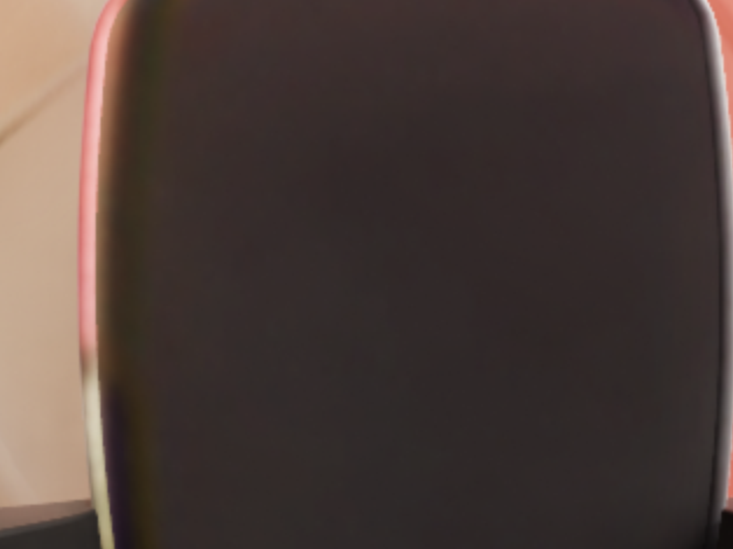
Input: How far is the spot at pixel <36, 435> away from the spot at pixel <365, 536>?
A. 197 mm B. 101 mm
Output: B
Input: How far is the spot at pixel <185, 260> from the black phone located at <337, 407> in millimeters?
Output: 24 mm
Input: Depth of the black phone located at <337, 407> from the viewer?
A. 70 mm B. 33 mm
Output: A
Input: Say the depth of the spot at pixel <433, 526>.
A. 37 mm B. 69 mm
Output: B
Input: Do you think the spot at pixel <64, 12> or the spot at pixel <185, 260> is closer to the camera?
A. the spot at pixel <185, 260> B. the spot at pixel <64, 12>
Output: A
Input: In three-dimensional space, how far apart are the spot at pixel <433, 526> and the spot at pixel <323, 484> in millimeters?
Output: 13 mm
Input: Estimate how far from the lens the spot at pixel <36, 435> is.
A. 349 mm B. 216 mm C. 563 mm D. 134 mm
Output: D
